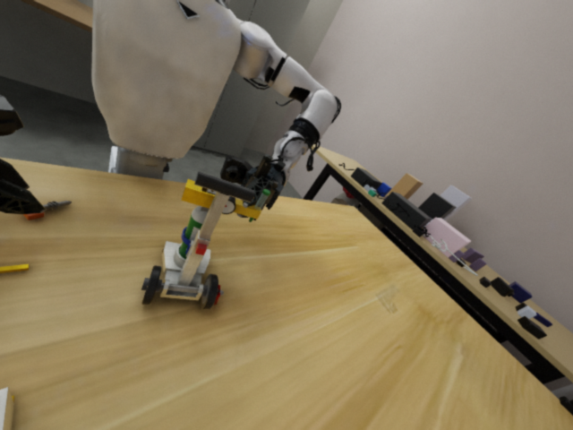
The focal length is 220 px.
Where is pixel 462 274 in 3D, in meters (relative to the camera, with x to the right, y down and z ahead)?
(0.789, 0.271, 1.028)

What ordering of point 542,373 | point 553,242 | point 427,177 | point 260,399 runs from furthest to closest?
point 427,177 → point 553,242 → point 542,373 → point 260,399

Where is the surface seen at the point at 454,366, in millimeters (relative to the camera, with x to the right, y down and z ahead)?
(373, 341, 508)

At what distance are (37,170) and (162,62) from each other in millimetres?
265

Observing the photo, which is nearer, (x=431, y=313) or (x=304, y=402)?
(x=304, y=402)

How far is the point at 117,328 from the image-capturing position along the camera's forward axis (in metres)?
0.240

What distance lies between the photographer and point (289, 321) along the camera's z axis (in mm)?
369

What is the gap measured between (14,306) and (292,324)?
0.335 metres

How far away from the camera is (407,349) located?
0.470m

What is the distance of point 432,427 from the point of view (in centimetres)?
35.9

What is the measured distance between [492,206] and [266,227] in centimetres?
178.4

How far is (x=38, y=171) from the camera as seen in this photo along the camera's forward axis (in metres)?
0.335

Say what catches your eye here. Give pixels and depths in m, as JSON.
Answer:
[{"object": "handle", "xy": [218, 205], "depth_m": 0.231}, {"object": "wheel axle", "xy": [150, 285], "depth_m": 0.251}]

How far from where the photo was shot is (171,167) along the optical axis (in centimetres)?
185.9

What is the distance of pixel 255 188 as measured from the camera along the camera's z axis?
1.019ft

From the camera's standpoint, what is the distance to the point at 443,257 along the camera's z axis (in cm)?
108.7

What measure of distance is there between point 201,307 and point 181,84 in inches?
14.28

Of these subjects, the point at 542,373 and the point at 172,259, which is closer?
the point at 172,259
